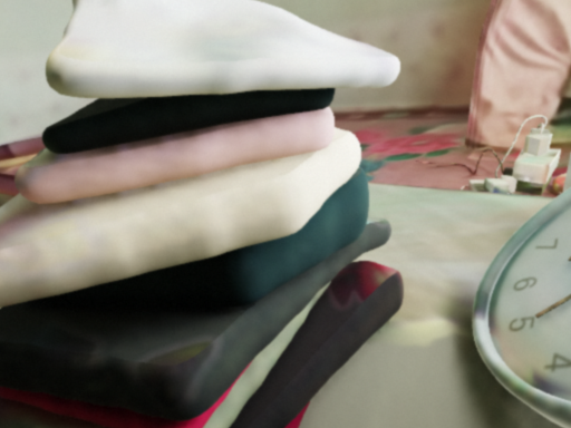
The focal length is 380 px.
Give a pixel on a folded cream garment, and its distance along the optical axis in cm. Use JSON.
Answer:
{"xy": [193, 207], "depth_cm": 20.0}

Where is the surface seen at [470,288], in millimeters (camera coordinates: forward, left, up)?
(475, -233, -94)

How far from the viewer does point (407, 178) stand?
120.4 centimetres

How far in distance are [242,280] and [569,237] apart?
0.350 metres

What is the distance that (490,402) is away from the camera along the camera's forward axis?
321mm

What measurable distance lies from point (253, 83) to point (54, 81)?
9.3cm

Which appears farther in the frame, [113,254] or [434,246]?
[434,246]

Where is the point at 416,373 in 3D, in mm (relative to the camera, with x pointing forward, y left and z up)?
(357, -125, -154)

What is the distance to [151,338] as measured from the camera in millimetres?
234

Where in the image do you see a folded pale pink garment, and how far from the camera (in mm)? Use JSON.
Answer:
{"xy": [73, 174], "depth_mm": 215}

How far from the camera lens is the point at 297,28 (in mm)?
255

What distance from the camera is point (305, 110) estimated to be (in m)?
0.254

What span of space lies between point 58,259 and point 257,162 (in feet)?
0.419

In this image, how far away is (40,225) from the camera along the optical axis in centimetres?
20.3

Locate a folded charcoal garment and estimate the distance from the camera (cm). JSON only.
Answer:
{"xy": [138, 360], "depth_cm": 21.4}

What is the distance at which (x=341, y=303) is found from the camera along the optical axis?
14.79 inches

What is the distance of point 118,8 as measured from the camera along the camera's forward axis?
0.721 feet

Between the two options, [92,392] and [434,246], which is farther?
[434,246]

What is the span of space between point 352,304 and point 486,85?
4.663 ft
